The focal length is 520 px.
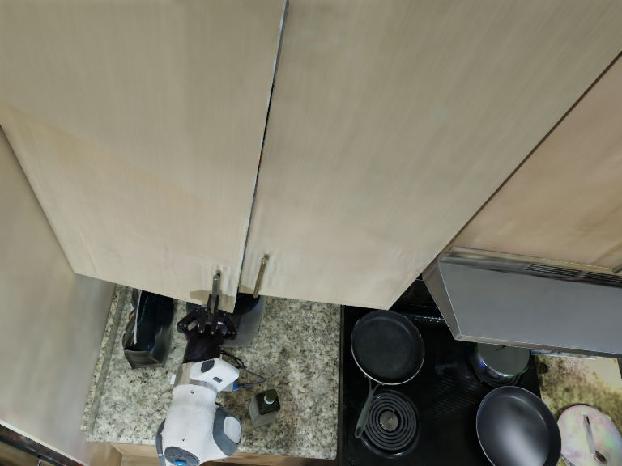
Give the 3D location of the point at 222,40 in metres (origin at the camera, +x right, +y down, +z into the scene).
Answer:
(-0.100, -0.217, 0.586)

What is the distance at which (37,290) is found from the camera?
1.07 metres

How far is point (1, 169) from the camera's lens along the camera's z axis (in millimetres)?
842

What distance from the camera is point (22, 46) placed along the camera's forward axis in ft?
2.16

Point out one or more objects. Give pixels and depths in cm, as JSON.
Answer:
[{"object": "black frying pan", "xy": [500, 424], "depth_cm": 185.8}, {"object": "dark green glass bottle", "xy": [269, 410], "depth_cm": 158.0}, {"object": "metal pot", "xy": [470, 349], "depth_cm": 193.2}]

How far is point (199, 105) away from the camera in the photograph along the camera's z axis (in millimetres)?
686

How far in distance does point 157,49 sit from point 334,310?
4.975 ft

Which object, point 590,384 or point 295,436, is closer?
point 295,436

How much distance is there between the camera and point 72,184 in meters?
0.93

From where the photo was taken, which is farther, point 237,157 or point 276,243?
point 276,243

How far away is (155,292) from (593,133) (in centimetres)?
101.2

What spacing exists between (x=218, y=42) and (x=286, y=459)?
1.98 metres

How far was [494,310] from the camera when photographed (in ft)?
3.76

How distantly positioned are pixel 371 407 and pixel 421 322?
0.38 metres

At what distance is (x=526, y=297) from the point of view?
116.1cm

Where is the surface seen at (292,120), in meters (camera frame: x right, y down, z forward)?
(-0.027, -0.166, 0.769)

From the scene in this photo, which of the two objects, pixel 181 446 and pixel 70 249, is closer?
pixel 181 446

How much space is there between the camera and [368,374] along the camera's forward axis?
5.940 feet
